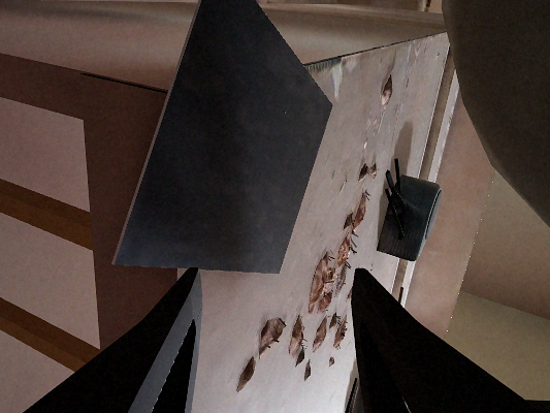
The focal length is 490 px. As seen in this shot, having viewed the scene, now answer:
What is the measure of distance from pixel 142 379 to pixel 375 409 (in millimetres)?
63

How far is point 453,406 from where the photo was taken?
0.260ft

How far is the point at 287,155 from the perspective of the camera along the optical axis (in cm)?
21.9

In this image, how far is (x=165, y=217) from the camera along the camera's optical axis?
0.15m

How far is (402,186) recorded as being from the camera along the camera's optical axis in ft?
1.57

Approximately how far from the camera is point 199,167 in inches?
6.20

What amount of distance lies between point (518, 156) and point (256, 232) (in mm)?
187

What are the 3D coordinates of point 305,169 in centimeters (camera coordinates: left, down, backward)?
(-1.6, -1.8, -24.5)

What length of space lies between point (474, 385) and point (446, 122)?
0.58 meters

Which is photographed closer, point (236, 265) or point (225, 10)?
point (225, 10)

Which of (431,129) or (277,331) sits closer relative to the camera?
(277,331)

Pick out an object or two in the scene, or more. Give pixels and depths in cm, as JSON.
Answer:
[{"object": "dark grey scraper plate", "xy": [218, 105], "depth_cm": 15.7}, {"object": "dark grey tape measure", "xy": [407, 237], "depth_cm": 47.5}]

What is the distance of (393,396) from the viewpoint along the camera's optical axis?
0.404ft

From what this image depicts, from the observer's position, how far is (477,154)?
0.65 m

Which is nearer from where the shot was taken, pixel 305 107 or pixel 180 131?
pixel 180 131

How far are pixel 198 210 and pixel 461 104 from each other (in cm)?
56.6

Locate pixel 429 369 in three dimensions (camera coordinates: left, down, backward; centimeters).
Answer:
(-2.8, 3.0, -8.9)

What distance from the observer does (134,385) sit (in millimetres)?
84
